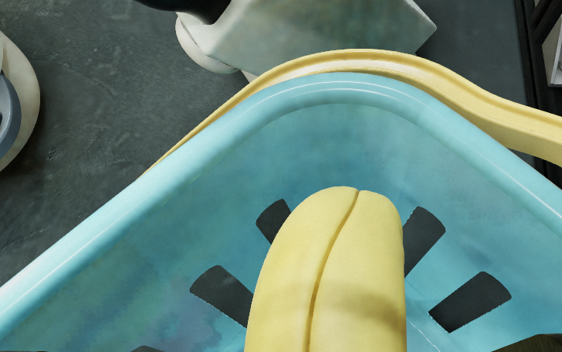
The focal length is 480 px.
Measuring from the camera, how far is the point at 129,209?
132 mm

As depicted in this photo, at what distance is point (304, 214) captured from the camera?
10.7 centimetres

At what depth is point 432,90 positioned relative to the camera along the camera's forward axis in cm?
13.8

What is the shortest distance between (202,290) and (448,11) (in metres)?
0.224

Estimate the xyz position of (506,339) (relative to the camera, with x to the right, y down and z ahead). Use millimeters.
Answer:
(87, 63, 177)

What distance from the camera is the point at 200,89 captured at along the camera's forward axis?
29.4cm

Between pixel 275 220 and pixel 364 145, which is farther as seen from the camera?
pixel 275 220

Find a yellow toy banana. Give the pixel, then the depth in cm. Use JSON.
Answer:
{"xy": [347, 268], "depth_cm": 9.2}

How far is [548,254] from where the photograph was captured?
127 millimetres

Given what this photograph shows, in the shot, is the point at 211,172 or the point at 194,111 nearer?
the point at 211,172

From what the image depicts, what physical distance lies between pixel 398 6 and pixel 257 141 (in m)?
0.121

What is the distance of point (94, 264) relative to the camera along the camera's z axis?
5.33 inches

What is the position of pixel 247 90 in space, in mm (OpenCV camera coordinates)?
(-10, -26, 148)

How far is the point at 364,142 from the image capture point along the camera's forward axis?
15.5 cm

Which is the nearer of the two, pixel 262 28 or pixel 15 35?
pixel 262 28

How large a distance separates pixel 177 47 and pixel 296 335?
256mm

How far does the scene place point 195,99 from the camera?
0.293 m

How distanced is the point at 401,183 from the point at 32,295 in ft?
0.367
